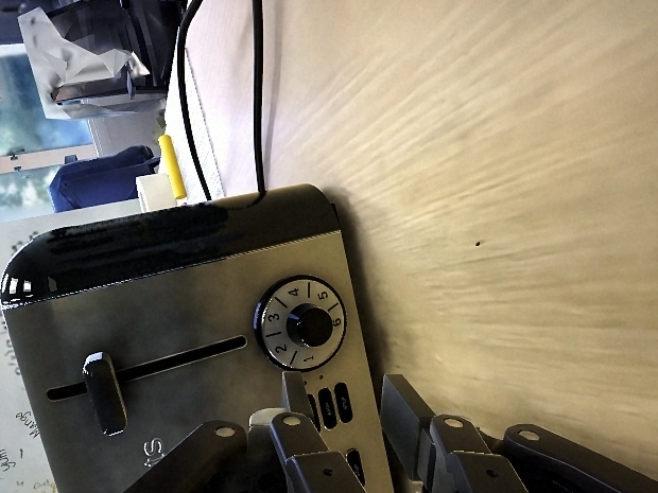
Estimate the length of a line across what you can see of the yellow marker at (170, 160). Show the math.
Physical size ~ 9.9 cm
Edges: (163, 134), (181, 199)
Apparent size = sqrt((181 - 163)**2 + (199 - 134)**2) = 67 px
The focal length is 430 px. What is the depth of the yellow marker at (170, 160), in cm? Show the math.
Distance from the camera = focal length * physical size / apparent size = 430 * 9.9 / 67 = 63.5 cm
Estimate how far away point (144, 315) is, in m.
0.204
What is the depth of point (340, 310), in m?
0.231
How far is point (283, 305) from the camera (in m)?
0.219
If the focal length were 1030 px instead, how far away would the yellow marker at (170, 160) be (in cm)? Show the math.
Distance from the camera = focal length * physical size / apparent size = 1030 * 9.9 / 67 = 152.2 cm
